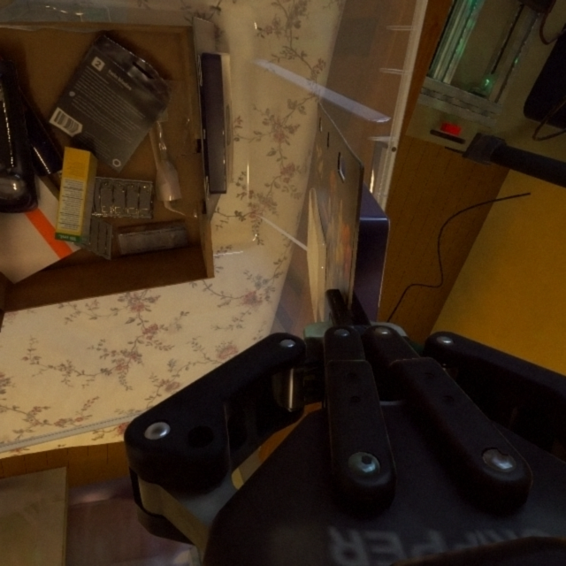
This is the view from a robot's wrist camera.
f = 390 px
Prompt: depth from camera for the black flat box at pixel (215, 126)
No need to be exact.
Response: Approximately 42 cm.

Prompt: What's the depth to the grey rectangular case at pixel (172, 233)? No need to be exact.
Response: Approximately 55 cm.

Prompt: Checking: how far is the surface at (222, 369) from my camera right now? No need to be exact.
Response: The surface at (222, 369) sits about 11 cm away.

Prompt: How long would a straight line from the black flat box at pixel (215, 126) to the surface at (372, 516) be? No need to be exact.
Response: About 42 cm apart.

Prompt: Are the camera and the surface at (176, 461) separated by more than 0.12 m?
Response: No

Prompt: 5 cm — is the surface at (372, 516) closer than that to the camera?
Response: No

